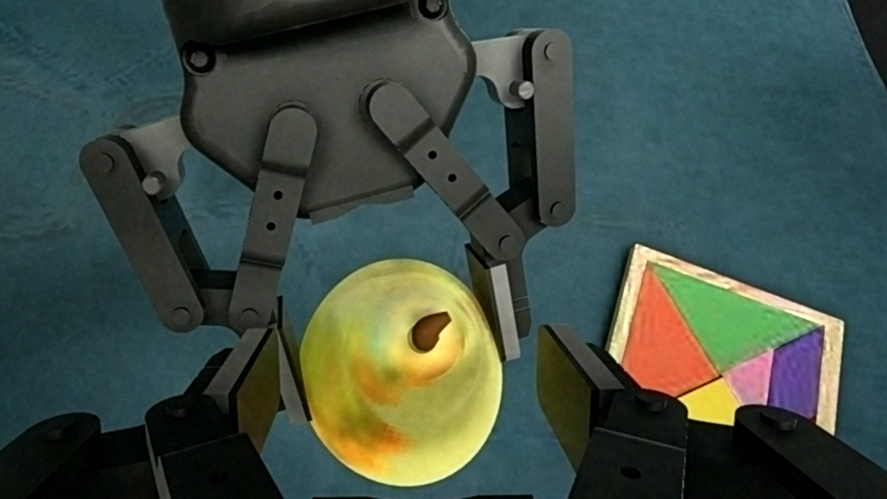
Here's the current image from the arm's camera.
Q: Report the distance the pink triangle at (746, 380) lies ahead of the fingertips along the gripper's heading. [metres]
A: Roughly 0.150 metres.
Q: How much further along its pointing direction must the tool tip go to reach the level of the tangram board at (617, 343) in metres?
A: Roughly 0.161 metres.
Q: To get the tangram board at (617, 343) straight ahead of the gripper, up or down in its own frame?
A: Down.
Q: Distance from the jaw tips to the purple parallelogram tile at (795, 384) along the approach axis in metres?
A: Roughly 0.149 metres.
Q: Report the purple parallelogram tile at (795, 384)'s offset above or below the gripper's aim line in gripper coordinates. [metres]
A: Down 0.082 metres.
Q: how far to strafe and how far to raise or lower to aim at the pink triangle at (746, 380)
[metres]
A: Right 0.190 metres, down 0.080 metres.
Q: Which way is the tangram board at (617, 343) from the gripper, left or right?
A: Right.
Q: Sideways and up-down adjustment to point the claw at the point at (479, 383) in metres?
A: Right 0.020 metres, down 0.012 metres.
